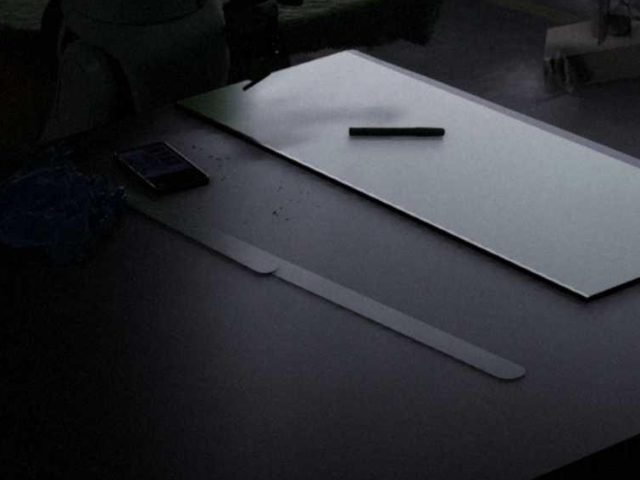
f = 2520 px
Prompt: What's the distance to the point at (371, 109) from the camera position, in cm? Roughly is fine.
Response: Roughly 354 centimetres

Prompt: the depth at the point at (70, 86), in cm? Roughly is fine.
Response: Roughly 380 centimetres

Prompt: Range to the point at (329, 21), in cm? Roughly is fine.
Response: Roughly 413 centimetres

